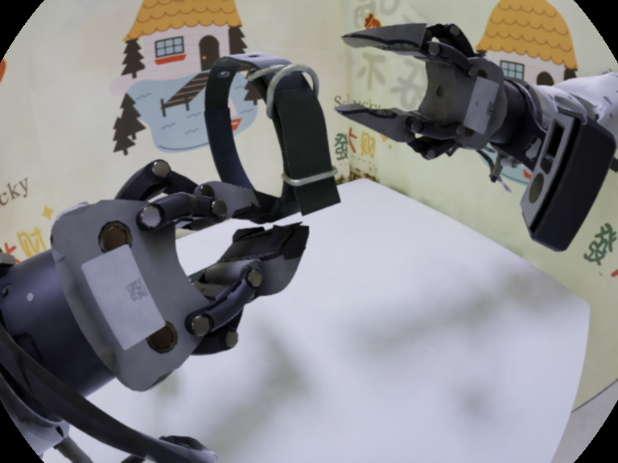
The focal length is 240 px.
Query: The spot at 252,460 vs the coiled black dog collar at 308,161: is the first one nearer the camera?
Result: no
Query: Could you figure out which of the spot at 170,245 and the spot at 372,366 is farther away?
Result: the spot at 372,366
Query: Need depth of the spot at 391,361 from the camera. A rough figure will do. Don't use digits.
Result: twenty-one centimetres
Query: Does the spot at 439,55 appear deeper in the image than the spot at 188,346?
Result: yes
Query: how far away is the spot at 146,194 from the camera in this shot
A rough figure will do. Don't use digits.
Result: eight centimetres
Query: Now find how far the coiled black dog collar at 308,161 is from the spot at 146,194. A rough figure will do. Don't use digits.
Result: seven centimetres
